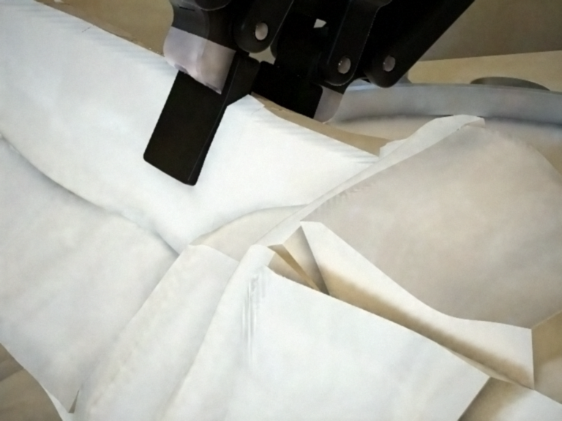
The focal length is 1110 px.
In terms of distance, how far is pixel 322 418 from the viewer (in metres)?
0.202

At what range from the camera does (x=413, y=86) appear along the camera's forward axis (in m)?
0.781

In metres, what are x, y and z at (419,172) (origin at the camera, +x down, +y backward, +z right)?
(-0.008, -0.225, 0.028)

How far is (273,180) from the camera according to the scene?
28.2cm

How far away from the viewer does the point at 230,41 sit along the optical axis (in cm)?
28.9

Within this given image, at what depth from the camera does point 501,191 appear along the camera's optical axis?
22.3 centimetres

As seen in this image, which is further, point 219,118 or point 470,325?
point 219,118

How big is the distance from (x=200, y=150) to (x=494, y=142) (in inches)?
3.43

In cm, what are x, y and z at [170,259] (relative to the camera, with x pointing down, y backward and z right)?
(1.3, -30.2, -3.0)

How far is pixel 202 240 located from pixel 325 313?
90 millimetres

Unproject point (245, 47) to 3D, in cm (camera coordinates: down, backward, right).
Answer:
(-4.2, -28.5, -0.9)

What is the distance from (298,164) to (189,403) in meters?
0.073

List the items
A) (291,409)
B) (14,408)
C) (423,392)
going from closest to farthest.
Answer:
(423,392) < (291,409) < (14,408)

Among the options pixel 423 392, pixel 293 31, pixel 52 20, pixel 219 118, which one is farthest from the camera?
pixel 52 20

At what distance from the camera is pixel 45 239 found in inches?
13.35

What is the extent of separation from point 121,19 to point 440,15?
0.514 m

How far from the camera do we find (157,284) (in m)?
0.291

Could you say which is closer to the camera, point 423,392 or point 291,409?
point 423,392

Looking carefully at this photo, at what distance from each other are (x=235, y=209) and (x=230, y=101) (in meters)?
0.029

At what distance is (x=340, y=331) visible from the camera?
20.1cm

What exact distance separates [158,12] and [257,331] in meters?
0.635

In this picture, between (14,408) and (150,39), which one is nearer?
(14,408)

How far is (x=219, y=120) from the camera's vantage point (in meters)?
0.292
